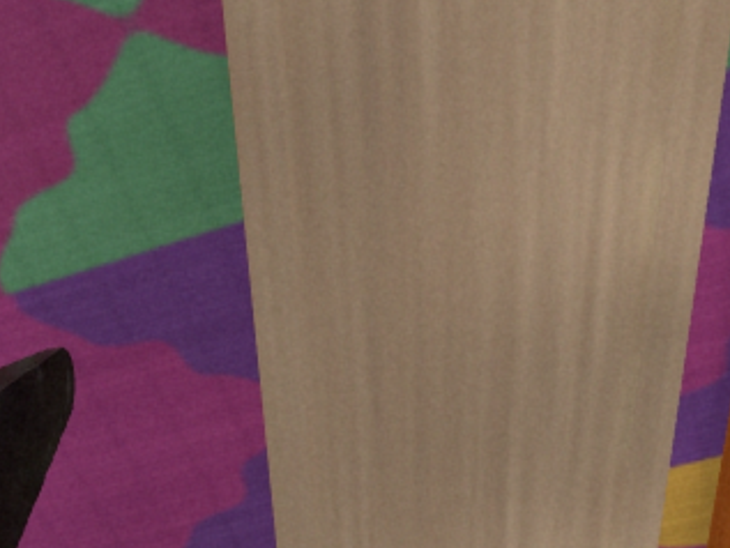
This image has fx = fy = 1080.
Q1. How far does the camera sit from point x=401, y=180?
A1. 177 millimeters

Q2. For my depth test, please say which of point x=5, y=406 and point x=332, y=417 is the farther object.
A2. point x=332, y=417

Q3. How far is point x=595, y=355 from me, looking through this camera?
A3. 193 millimeters

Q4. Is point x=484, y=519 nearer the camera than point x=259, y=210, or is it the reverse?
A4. point x=259, y=210

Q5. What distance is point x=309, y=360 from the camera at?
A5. 194 millimeters

